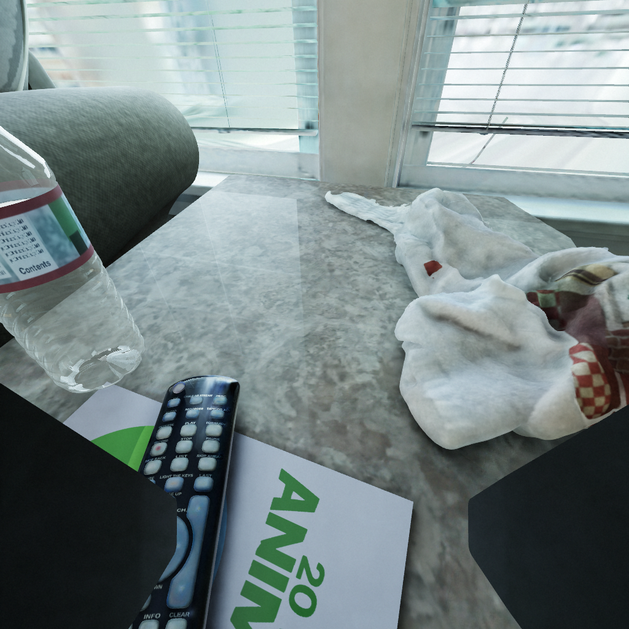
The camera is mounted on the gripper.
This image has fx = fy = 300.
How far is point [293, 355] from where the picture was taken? 252 millimetres
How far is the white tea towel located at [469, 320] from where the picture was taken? 231 millimetres
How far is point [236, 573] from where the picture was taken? 148 millimetres
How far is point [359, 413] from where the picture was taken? 214 millimetres
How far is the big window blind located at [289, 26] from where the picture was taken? 505 millimetres
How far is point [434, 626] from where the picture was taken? 137 millimetres
